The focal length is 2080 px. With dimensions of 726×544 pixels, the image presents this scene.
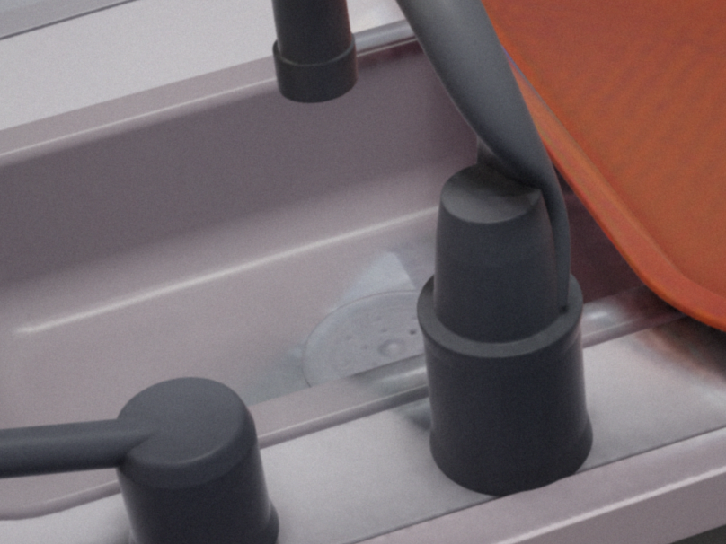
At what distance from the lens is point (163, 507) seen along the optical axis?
506mm

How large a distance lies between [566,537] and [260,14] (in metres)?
0.273

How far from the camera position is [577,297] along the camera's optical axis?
0.522 m

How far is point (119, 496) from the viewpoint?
55.3 centimetres

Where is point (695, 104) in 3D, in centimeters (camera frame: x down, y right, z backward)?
(-5.3, 10.4, -65.2)

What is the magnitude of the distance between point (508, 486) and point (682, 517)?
1.82 inches

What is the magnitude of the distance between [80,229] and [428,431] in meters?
0.189

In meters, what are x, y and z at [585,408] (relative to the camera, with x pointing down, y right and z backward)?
(0.035, 0.058, -0.541)

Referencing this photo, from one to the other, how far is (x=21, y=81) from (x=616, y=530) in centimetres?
29.0

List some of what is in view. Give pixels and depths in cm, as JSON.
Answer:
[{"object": "faucet", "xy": [512, 435], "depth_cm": 52.5}, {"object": "tap knob", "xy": [225, 509], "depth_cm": 51.0}]

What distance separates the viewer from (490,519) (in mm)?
529

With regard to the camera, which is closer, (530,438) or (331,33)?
(530,438)

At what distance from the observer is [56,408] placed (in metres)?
0.676

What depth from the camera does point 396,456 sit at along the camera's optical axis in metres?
0.553

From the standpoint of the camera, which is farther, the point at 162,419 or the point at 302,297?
the point at 302,297

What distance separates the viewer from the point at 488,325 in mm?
508

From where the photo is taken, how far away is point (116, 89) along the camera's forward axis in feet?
2.316

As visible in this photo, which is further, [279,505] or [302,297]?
[302,297]
